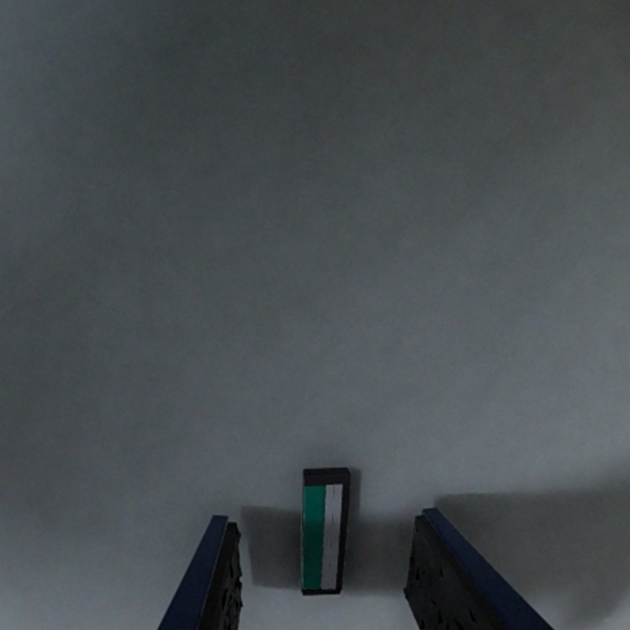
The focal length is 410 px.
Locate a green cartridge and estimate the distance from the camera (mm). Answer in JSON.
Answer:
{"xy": [320, 514], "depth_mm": 88}

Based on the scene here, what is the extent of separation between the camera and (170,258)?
0.278 feet

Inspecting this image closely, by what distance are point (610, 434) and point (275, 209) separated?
11.6 cm

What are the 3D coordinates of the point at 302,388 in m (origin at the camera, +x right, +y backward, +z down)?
(-0.003, -0.090, 0.016)

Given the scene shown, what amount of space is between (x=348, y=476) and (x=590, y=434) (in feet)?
0.239

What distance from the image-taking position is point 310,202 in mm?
86

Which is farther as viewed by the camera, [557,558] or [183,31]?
[557,558]

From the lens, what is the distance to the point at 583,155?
0.090 meters

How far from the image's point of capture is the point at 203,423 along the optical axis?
3.49 inches

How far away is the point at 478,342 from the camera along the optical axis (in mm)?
92

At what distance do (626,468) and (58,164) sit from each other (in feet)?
0.612

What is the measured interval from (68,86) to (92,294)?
5.5 cm

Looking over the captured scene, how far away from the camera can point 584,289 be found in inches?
3.67

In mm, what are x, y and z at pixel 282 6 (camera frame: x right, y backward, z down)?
(-7, -81, -76)

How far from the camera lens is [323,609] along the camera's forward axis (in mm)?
96

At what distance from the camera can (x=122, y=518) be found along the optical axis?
0.089m

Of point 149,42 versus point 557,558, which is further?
point 557,558
